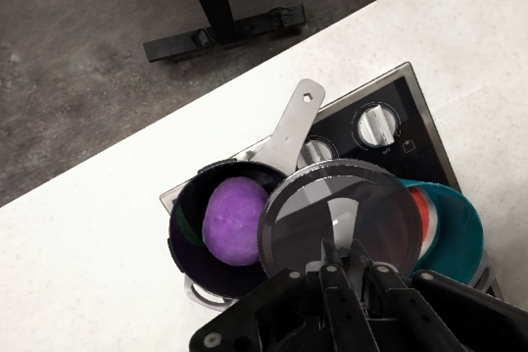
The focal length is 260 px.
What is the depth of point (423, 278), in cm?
11.5
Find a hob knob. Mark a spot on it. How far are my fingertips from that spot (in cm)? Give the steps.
Where the fingertips would meet: at (339, 252), depth ≈ 17.0 cm
Hob knob: at (384, 125), depth ≈ 25.5 cm
Ahead = object depth - fingertip depth = 25.5 - 17.0 = 8.5 cm
Right of the fingertips ≈ 6.3 cm
Down from the fingertips ≈ -10.8 cm
Distance = √(ahead² + right² + down²) = √(8.5² + 6.3² + (-10.8)²) = 15.1 cm
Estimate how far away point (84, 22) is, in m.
1.017
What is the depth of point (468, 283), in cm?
22.4
